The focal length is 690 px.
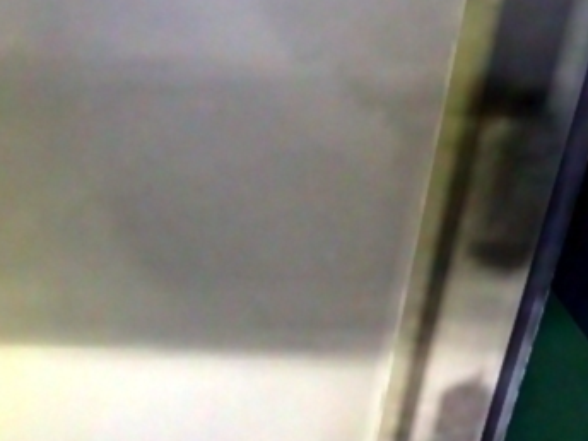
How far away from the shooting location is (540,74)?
0.227 feet

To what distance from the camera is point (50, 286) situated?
0.07m

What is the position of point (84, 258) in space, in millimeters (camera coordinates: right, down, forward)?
(-22, 4, 72)

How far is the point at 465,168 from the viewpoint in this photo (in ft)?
0.24

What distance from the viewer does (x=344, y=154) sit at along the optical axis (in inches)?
2.72

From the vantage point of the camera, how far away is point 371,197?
2.84 inches

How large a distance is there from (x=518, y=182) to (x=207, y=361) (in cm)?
3.9

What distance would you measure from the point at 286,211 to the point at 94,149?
0.02m

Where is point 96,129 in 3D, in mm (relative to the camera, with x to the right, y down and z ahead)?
(-19, -9, 65)

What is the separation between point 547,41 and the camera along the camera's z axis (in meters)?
0.07

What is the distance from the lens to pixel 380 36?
63mm

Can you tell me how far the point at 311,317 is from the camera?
80 mm

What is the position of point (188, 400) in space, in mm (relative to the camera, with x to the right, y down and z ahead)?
(-13, 21, 84)

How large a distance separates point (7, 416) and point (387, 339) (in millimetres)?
45

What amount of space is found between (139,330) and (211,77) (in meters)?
0.03

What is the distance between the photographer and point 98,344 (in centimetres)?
7.9

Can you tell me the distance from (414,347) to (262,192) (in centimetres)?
2.9
